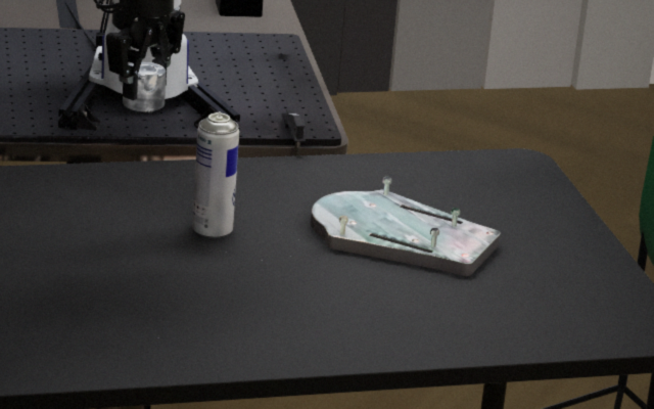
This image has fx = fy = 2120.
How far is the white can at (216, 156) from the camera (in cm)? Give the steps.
Physical size: about 19.0 cm
Edges: (211, 238), (219, 111)
Size in the image = sqrt((219 - 211)^2 + (238 - 111)^2) = 127 px
Distance = focal length * physical size / size in the image = 2120 * 19.0 / 127 = 317.2 cm
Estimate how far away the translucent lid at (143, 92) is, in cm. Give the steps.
Physical size: about 7.2 cm
Edges: (142, 111), (147, 62)
Size in the image = sqrt((147 - 142)^2 + (111 - 62)^2) = 49 px
Distance = focal length * physical size / size in the image = 2120 * 7.2 / 49 = 311.5 cm
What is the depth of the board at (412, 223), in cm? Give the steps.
Physical size: about 28.6 cm
Edges: (313, 203), (499, 241)
Size in the image = sqrt((499 - 313)^2 + (241 - 203)^2) = 190 px
Distance = focal length * physical size / size in the image = 2120 * 28.6 / 190 = 319.1 cm
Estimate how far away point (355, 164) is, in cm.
337.4
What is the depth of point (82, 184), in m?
3.228
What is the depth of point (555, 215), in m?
3.260
